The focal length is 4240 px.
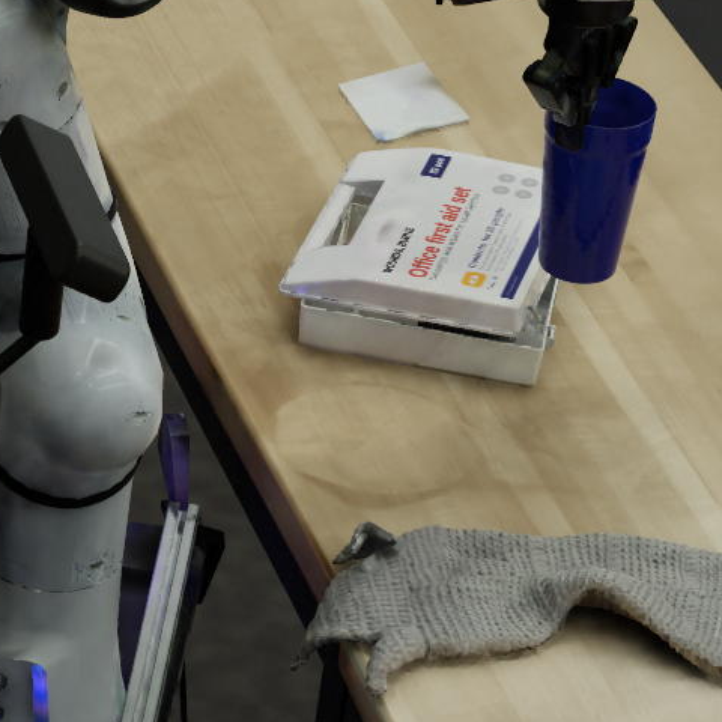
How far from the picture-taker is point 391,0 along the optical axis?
3963mm

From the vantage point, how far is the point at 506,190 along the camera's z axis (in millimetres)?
3556

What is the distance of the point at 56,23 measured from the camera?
2874 millimetres

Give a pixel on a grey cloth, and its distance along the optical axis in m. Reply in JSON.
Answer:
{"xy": [647, 584], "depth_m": 3.189}

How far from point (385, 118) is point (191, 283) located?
0.34 meters

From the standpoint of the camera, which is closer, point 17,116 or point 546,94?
point 17,116

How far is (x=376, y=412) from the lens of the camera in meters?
3.40

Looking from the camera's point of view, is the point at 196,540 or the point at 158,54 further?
the point at 158,54

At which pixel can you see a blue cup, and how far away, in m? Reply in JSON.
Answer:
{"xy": [590, 214], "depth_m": 3.323}

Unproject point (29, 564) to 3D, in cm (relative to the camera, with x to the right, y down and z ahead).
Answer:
(-24.0, 14.7, 306.7)

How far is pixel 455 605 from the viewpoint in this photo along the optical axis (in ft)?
10.37

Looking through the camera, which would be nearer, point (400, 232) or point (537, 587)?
point (537, 587)

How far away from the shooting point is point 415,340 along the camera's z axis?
11.295 ft

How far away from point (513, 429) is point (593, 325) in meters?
0.18

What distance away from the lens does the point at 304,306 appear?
3.44 m

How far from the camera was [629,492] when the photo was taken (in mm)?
3351

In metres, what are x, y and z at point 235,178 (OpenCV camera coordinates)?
(-0.109, -0.158, 3.671)

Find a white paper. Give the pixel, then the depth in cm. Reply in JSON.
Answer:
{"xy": [403, 101], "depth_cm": 380.8}

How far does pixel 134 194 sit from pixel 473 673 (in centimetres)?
67.7

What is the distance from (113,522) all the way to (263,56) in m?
0.88
